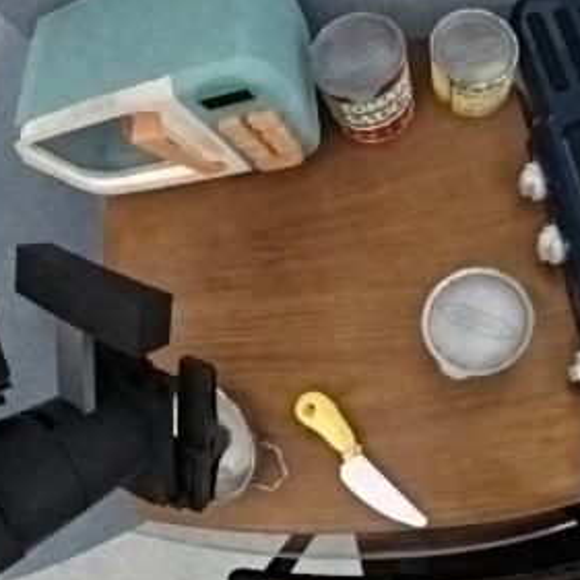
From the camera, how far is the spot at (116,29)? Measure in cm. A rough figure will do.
26 cm
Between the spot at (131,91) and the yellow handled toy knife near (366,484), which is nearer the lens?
the spot at (131,91)
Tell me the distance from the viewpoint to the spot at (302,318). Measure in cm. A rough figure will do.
36 cm
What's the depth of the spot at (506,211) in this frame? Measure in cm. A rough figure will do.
31 cm
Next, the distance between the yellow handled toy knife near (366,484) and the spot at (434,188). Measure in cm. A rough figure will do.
23 cm
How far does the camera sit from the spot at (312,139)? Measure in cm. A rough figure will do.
32 cm
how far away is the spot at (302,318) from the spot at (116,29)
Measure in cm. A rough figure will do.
24 cm
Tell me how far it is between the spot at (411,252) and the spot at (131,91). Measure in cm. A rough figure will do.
22 cm
